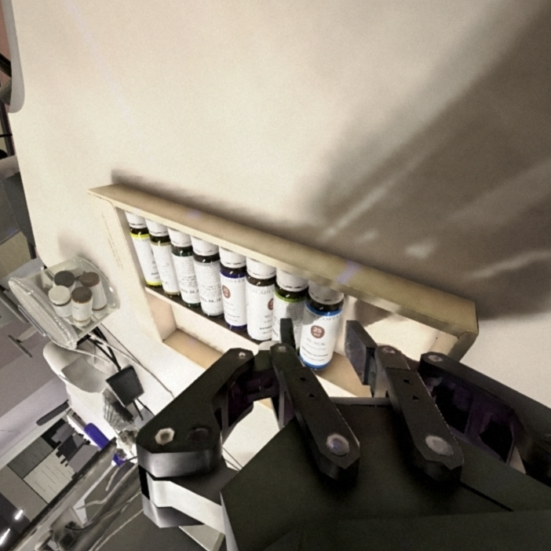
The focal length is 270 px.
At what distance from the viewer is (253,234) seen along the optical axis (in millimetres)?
176

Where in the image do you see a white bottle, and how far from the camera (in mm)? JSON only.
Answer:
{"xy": [320, 340], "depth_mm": 174}

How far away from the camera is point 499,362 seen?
0.149m

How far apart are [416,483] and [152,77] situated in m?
0.227

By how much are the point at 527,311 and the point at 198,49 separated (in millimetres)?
210

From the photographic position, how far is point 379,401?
9.7 centimetres

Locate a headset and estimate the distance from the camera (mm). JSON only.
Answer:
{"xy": [64, 360], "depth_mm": 583}

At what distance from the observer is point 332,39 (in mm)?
110

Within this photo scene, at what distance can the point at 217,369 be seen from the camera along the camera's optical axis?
0.350ft

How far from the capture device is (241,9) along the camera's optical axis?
0.393ft

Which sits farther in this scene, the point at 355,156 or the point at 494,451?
the point at 355,156

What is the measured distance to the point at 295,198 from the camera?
0.515 ft

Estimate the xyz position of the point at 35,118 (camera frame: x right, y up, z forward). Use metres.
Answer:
(-0.232, 0.152, 0.248)

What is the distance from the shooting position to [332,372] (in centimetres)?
19.7

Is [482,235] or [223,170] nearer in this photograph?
[482,235]

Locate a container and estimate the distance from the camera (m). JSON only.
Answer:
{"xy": [89, 289], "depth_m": 0.348}

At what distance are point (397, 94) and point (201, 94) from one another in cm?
10.6

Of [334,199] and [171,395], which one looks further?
[171,395]

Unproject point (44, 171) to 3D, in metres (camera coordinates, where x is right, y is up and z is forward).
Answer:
(-0.266, 0.119, 0.296)

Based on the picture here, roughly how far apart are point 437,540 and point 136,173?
0.256 meters
